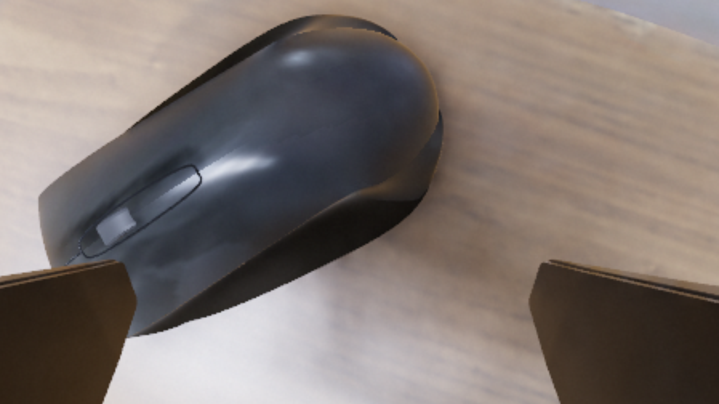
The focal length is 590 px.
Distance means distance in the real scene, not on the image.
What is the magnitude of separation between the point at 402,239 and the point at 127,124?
9.1 cm

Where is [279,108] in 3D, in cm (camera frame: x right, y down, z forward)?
(-1.9, -2.2, 14.0)

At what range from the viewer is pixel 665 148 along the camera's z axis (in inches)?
7.04

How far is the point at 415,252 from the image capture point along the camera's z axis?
0.585 ft

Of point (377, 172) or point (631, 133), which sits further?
point (631, 133)

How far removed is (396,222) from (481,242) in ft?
0.086

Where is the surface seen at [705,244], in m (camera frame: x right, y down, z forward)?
(0.102, 0.013, 0.178)

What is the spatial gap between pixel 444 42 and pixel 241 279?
0.305 ft

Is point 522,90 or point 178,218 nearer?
point 178,218

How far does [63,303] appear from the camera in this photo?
82 mm

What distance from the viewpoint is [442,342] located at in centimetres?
17.7

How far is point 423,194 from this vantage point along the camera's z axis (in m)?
0.178

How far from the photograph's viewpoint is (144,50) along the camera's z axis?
0.182 meters

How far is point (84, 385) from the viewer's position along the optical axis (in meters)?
0.089

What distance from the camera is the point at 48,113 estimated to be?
0.181m

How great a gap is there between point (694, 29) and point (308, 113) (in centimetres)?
12.1
